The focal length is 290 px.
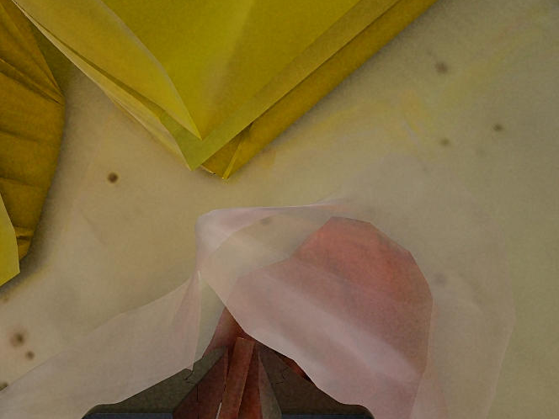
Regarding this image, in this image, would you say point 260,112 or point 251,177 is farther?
point 251,177

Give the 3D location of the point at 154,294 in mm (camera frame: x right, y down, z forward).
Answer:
(-74, 49, 167)

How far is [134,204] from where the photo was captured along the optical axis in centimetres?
17.3

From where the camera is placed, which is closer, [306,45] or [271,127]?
[306,45]

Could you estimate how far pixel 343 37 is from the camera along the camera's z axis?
0.144 m

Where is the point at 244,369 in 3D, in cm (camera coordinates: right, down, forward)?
(-1.9, 8.5, 15.6)

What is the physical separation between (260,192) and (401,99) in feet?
0.370

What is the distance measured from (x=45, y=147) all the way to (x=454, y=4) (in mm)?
289

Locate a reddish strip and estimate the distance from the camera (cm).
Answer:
[234,379], 15.6 cm

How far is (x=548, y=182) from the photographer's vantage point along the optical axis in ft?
0.629

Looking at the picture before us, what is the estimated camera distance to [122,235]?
0.170 metres

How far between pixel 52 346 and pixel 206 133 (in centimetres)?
16.7

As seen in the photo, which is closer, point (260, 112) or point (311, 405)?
point (311, 405)

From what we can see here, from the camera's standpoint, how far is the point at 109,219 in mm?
171

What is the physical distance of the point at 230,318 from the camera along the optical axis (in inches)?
6.39

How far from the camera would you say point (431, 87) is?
0.196 m

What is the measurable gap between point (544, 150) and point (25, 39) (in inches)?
12.31

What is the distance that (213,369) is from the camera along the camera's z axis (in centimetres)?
12.4
